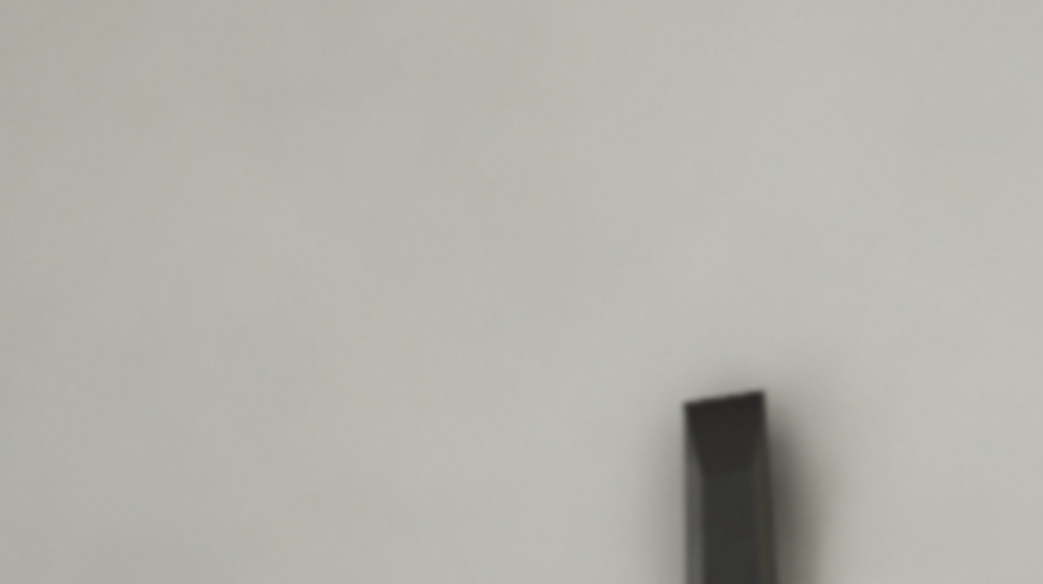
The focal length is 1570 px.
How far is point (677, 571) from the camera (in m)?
0.253
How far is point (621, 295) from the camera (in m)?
0.243
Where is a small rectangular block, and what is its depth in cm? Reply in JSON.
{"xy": [736, 571], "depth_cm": 23.6}
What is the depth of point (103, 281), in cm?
24.3
